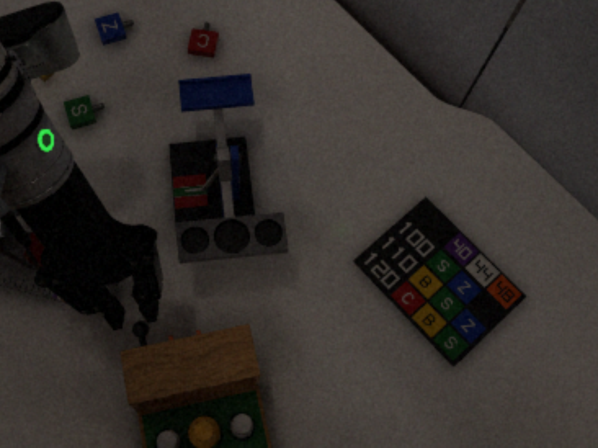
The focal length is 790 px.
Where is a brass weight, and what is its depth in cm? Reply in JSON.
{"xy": [198, 434], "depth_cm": 58.2}
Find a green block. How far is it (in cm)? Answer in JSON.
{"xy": [75, 107], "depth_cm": 72.3}
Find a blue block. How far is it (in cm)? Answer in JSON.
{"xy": [107, 31], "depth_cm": 75.3}
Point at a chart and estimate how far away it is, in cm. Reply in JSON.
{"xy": [443, 267], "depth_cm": 67.9}
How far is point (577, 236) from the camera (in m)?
0.70
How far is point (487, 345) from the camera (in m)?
0.66
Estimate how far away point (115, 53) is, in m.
0.76
